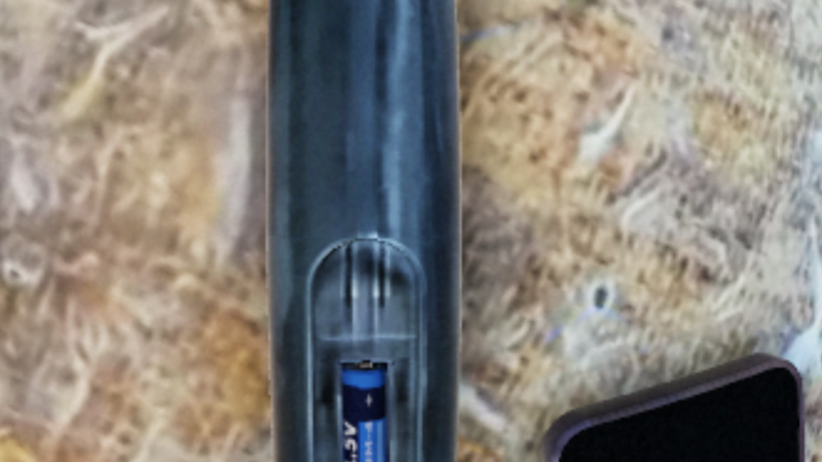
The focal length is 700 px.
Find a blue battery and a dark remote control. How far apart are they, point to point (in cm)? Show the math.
Blue battery: pixel (356, 445), depth ≈ 14.8 cm
Dark remote control: pixel (343, 180), depth ≈ 14.7 cm
Difference in the image plane ≈ 6.1 cm
Depth difference = 14.8 − 14.7 = 0.1 cm
Straight-line distance = √(difference in the image plane² + depth difference²) = √(6.1² + 0.1²) = 6.1 cm
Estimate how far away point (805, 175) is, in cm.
17.4
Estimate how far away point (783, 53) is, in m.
0.176
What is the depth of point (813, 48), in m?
0.176
